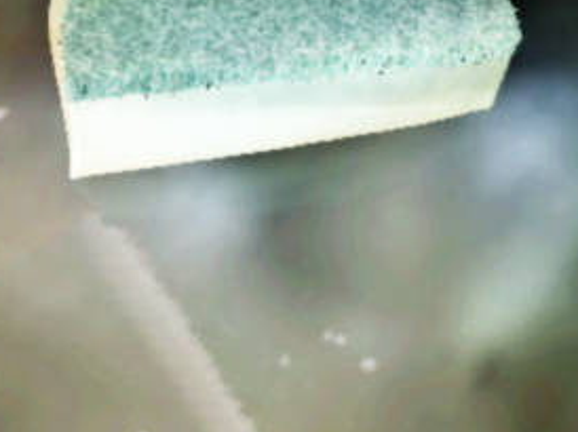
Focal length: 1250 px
<question>Say the depth of the spot at pixel (x=473, y=41). Use cm. Format: JSON</question>
<answer>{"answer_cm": 15.0}</answer>
<question>am i right that the spot at pixel (x=169, y=45) is further from camera than the spot at pixel (x=570, y=216)
Format: JSON</question>
<answer>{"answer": false}</answer>
<question>Distance of the green sponge at pixel (x=279, y=20) from the lens? Use cm. Format: JSON</question>
<answer>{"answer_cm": 14.5}</answer>
<question>Depth of the spot at pixel (x=108, y=32) from the viewer? Use cm. Format: JSON</question>
<answer>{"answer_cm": 14.5}</answer>
<question>From the camera's point of view, is the spot at pixel (x=391, y=79) more than 7 centimeters away? Format: JSON</question>
<answer>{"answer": true}</answer>
<question>What depth would a depth sensor at the camera report for the spot at pixel (x=285, y=30)? Use cm. Format: JSON</question>
<answer>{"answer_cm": 14.5}</answer>
